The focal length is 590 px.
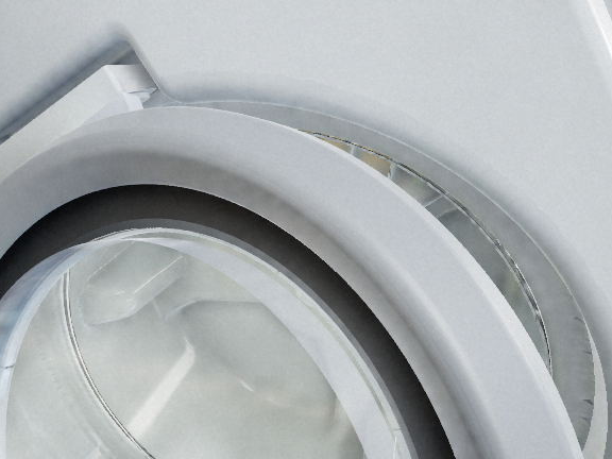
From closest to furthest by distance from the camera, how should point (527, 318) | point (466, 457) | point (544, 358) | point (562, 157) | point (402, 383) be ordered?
point (466, 457), point (402, 383), point (562, 157), point (544, 358), point (527, 318)

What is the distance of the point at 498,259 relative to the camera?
31.5 centimetres

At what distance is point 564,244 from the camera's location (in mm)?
176

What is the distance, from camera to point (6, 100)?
20.8 centimetres

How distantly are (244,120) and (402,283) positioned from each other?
0.063 meters

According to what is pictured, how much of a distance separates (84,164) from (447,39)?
0.110 meters

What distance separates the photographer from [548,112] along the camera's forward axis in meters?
0.161

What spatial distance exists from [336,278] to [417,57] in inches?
2.62

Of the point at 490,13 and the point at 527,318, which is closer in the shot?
the point at 490,13

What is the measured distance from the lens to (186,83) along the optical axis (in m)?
0.186

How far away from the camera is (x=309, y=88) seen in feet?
0.579

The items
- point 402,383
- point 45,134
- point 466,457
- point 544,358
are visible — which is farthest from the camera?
point 544,358

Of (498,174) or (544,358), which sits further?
(544,358)

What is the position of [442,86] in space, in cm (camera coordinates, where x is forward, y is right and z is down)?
(16.6, 3.9, -4.0)

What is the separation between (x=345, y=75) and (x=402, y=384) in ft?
0.290

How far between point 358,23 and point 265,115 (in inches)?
2.41

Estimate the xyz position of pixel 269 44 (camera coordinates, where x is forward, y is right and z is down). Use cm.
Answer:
(17.4, -1.1, -5.5)

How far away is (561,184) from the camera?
0.169 m

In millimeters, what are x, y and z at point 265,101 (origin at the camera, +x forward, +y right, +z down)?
(185, -13, -41)

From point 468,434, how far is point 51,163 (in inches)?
5.45

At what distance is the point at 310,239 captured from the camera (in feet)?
0.460

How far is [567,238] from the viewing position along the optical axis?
0.175m

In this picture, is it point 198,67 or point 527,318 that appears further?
point 527,318
